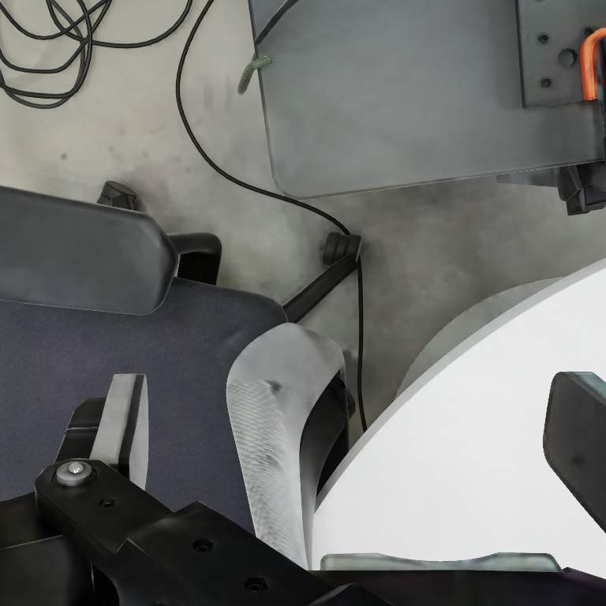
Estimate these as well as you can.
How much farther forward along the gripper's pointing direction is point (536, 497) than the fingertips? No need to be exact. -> 0.28 m.
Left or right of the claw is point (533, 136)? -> Right.
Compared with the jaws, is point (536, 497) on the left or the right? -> Right.
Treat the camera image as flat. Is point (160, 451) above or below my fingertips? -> Below.
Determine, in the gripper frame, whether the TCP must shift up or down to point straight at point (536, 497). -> Down.
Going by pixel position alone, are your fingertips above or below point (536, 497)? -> Above.
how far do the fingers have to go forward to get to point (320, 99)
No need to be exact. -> 0.34 m.
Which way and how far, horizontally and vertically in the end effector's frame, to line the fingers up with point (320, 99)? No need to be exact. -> Right 0.05 m, up 0.05 m.
